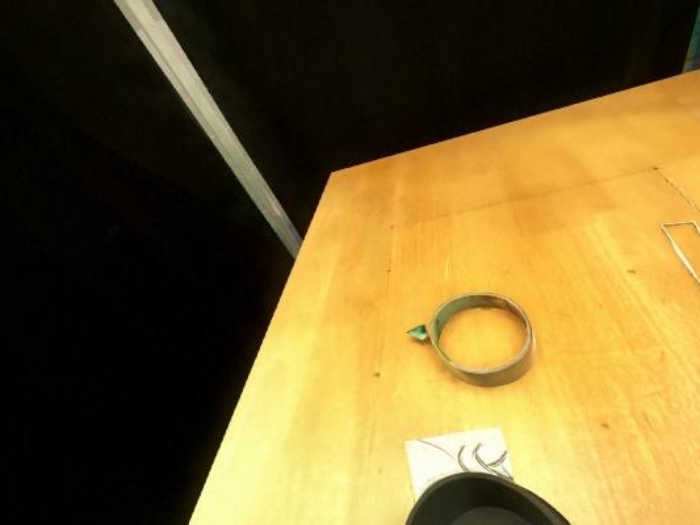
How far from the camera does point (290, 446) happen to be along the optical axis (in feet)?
0.924

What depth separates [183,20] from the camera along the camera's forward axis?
599mm

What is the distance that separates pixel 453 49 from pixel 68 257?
26.79 inches

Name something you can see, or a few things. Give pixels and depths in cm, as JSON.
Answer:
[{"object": "tape roll", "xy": [501, 372], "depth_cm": 23.9}]

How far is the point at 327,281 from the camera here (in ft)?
1.392

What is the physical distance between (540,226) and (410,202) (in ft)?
0.606

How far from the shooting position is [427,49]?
563mm

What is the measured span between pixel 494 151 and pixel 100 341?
0.650m

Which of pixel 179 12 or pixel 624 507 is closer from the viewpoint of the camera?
pixel 624 507

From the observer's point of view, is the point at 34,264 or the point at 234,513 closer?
the point at 234,513

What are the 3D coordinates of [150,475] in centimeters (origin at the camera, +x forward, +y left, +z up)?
(53.2, 31.9, -34.3)

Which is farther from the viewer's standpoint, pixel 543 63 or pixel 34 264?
pixel 543 63

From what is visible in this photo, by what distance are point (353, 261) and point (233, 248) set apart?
0.397 meters

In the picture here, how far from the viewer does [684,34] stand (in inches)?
22.04

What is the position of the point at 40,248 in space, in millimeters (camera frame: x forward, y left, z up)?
(426, 393, 18)

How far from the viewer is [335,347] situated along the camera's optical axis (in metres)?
0.341

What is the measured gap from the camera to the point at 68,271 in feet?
1.476

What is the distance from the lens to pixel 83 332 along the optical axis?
45.9 centimetres
